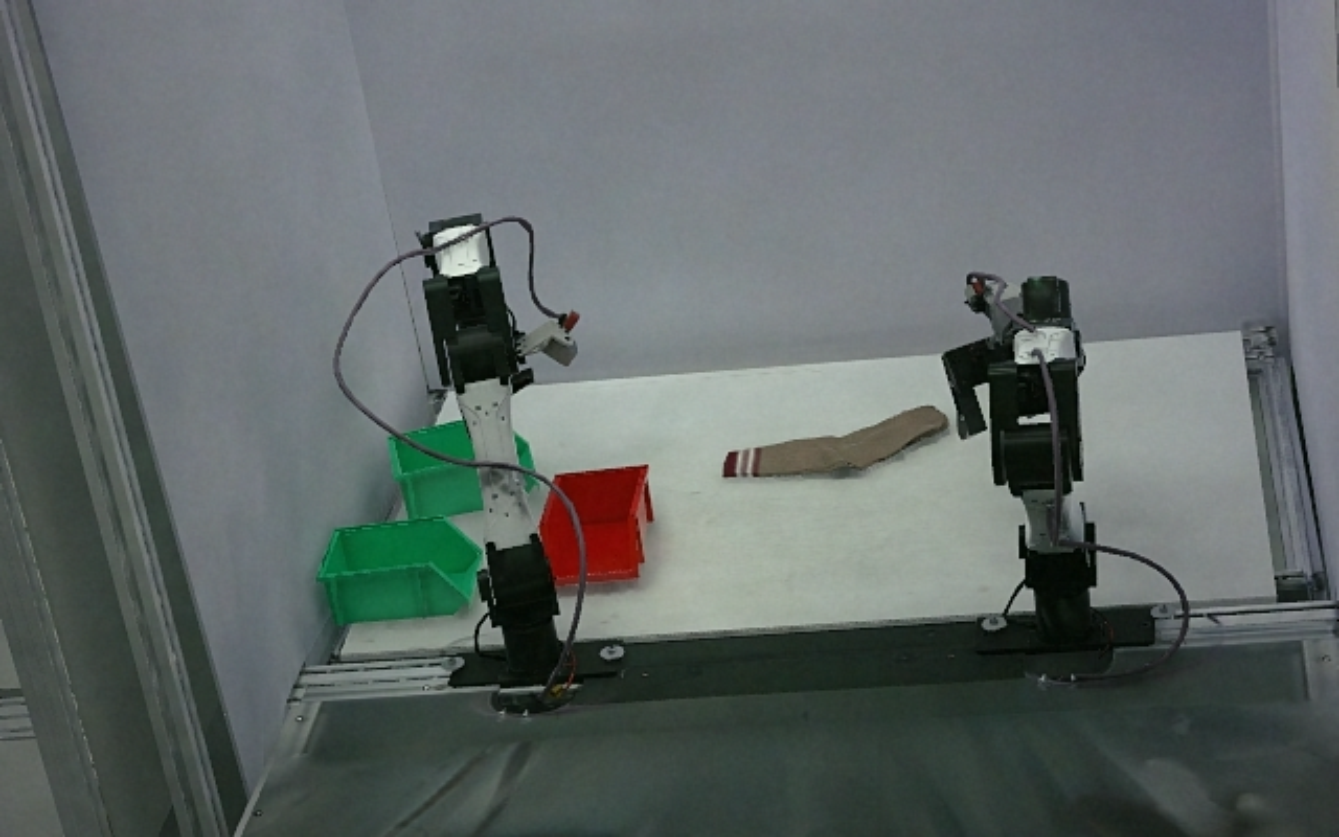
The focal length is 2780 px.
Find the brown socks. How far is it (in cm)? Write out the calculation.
Position in the image: (860, 442)
Endpoints: (741, 472), (941, 425)
Apparent size = sqrt((941 - 741)^2 + (472 - 425)^2) = 205 px
Physical size ≈ 26.9 cm
Depth = focal length * physical size / apparent size = 2780 * 26.9 / 205 = 364.8 cm
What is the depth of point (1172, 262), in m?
3.775
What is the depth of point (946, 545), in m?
3.362
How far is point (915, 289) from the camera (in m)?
3.837
